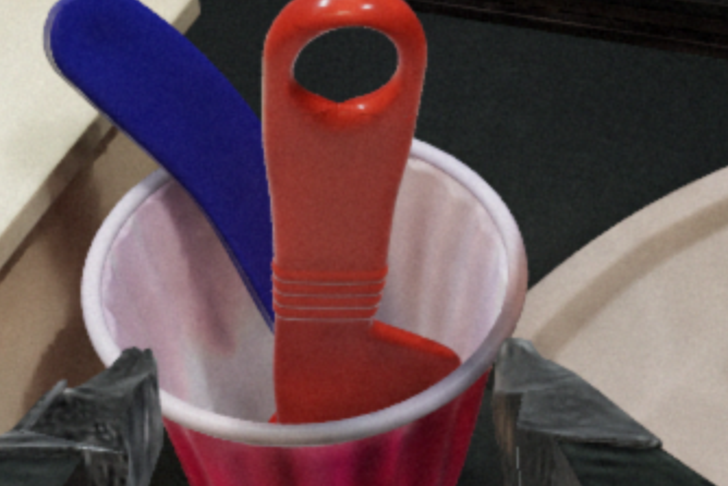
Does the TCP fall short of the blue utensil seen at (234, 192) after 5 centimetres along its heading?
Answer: Yep.
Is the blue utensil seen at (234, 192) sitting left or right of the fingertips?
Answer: Left.
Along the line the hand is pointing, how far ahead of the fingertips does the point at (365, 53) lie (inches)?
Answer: 13.2 inches.
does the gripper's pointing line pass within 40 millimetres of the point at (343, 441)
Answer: Nope.
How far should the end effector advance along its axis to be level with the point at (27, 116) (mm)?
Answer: 146 millimetres.
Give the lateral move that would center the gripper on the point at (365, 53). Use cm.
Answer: Right: 1.0 centimetres.
